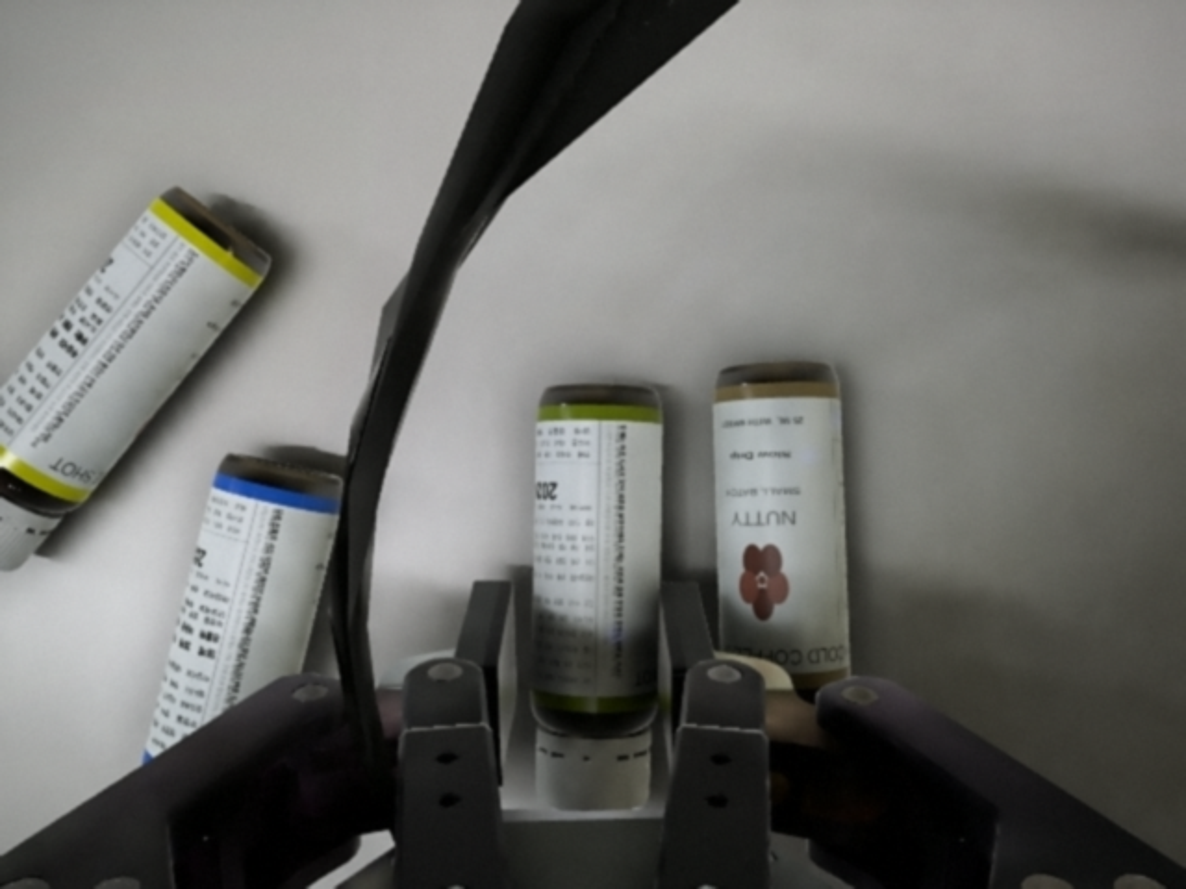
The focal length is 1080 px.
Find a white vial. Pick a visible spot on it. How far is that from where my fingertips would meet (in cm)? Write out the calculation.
Where the fingertips would meet: at (587, 630), depth ≈ 20.8 cm
White vial: at (619, 601), depth ≈ 19.5 cm
Ahead = object depth − fingertip depth = 19.5 − 20.8 = -1.3 cm
Right of the fingertips ≈ 0.6 cm
Down from the fingertips ≈ -0.8 cm
Total distance = √(ahead² + right² + down²) = √((-1.3)² + 0.6² + (-0.8)²) = 1.6 cm
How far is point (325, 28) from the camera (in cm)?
22.3
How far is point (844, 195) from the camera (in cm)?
22.2
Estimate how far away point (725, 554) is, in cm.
20.2
